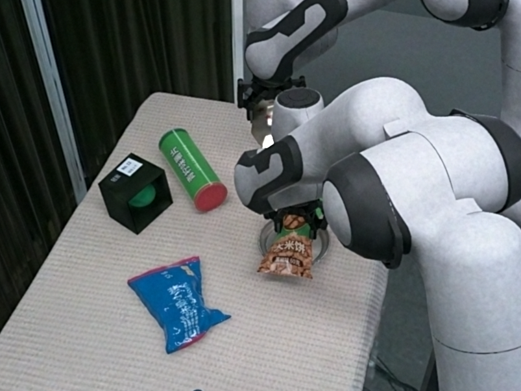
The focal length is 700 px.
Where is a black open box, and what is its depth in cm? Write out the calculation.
Location: (123, 179)
Edge pixels: (109, 217), (162, 168)
Span in pixels = √((162 − 109)² + (217 − 168)²) = 72 px
Real span ≈ 14.8 cm
Depth = focal length × real span ÷ span in pixels = 700 × 14.8 ÷ 72 = 143.9 cm
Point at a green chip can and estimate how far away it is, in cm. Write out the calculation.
Location: (187, 164)
Edge pixels: (173, 171), (201, 152)
Span in pixels = √((201 − 173)² + (171 − 152)²) = 34 px
Real span ≈ 6.9 cm
Depth = focal length × real span ÷ span in pixels = 700 × 6.9 ÷ 34 = 142.1 cm
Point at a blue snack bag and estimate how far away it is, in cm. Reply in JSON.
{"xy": [170, 299], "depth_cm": 122.9}
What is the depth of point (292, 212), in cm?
128.4
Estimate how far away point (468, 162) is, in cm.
67.5
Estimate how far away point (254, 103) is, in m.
1.419
